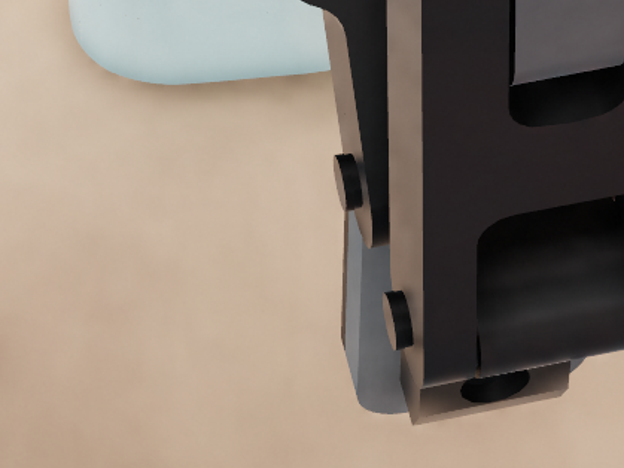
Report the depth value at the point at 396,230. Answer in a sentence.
I'd say 481mm.
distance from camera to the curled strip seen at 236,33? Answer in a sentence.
The camera is 584mm from the curled strip seen at 236,33.
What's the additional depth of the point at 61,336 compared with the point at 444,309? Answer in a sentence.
It's 101mm deeper.
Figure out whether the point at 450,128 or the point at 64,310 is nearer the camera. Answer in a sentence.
That would be the point at 450,128.
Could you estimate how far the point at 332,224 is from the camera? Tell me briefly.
Somewhere near 583mm.
